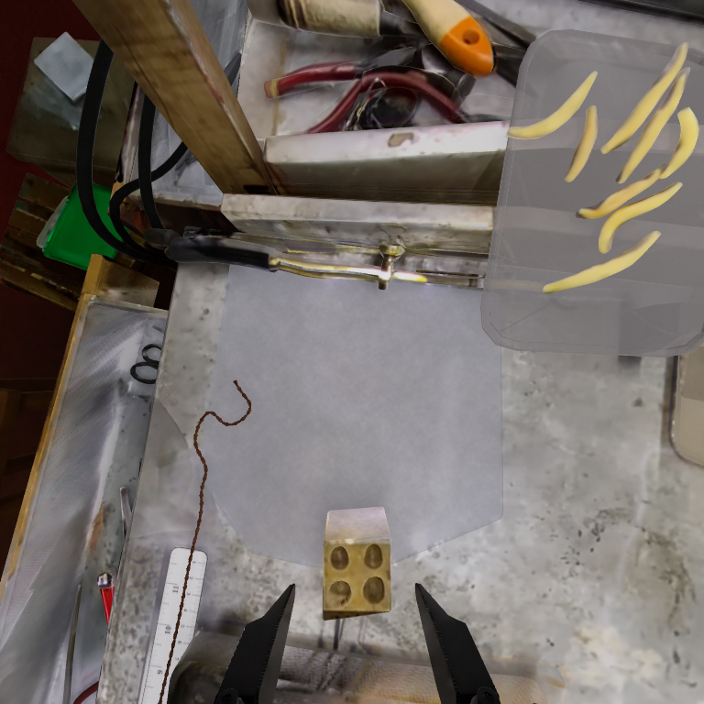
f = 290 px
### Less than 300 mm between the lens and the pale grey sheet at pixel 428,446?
yes

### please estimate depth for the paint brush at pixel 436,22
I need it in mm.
about 194 mm

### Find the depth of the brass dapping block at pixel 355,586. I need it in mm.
about 159 mm

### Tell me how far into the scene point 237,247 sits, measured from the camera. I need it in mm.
about 192 mm

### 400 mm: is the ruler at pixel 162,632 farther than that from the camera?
no

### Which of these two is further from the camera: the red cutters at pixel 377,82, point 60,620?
point 60,620

